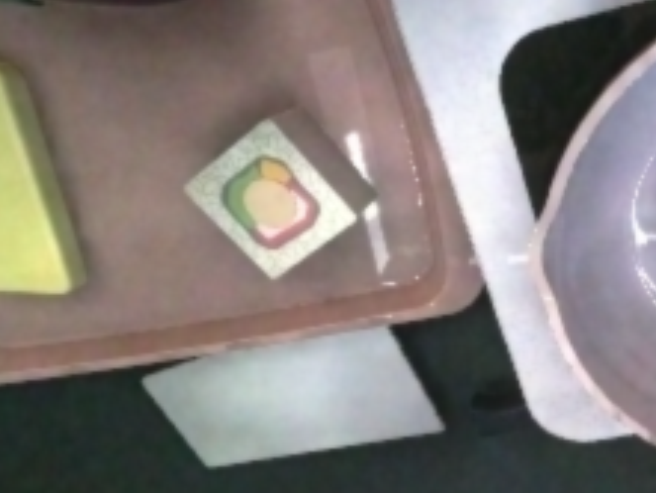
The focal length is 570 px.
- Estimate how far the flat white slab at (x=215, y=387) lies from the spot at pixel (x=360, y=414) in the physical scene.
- 5.8cm
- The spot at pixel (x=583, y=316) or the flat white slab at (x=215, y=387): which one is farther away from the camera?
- the flat white slab at (x=215, y=387)
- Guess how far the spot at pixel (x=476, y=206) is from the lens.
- 15.2cm
